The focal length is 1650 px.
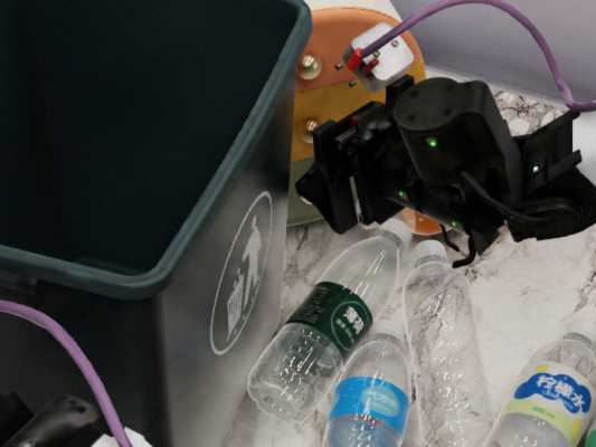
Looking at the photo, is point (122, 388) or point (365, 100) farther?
point (365, 100)

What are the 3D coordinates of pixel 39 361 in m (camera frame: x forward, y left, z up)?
(1.182, 0.185, -0.099)

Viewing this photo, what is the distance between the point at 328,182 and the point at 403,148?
0.070m

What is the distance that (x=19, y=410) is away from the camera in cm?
103.2

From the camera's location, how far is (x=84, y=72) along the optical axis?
4.540 ft

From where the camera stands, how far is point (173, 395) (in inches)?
47.21

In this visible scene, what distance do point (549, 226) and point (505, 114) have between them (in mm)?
457

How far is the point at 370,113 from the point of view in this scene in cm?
131.1

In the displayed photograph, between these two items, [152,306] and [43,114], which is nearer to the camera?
[152,306]

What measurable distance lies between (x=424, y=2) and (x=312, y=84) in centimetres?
34.7

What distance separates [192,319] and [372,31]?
284mm

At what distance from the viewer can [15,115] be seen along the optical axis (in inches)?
54.33

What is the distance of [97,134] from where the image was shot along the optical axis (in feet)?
4.686

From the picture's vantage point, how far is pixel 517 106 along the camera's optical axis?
5.506ft

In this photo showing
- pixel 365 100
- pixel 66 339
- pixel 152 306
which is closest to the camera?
pixel 66 339

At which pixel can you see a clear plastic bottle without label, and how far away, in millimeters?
(451, 370), 1365 millimeters

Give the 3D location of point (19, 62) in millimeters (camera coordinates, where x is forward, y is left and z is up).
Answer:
(1367, 230, 134)

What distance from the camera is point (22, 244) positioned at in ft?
4.722
